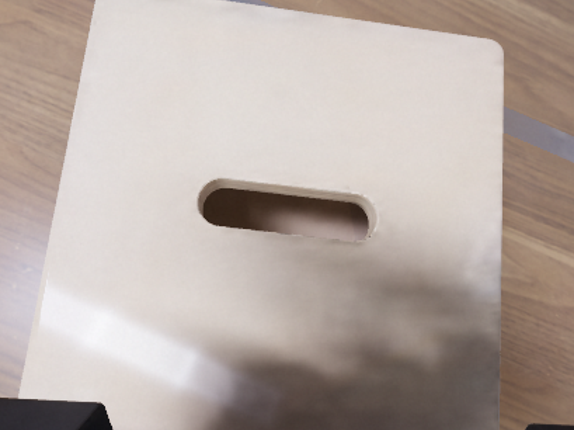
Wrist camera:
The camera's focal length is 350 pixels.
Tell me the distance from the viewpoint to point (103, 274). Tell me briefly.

Point (103, 274) has a depth from the camera of 10.7 cm.

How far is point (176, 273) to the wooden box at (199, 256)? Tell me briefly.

The straight-line distance between point (176, 273) and the wooden box at (199, 256) is 0.9 cm.

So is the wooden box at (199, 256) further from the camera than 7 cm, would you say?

yes

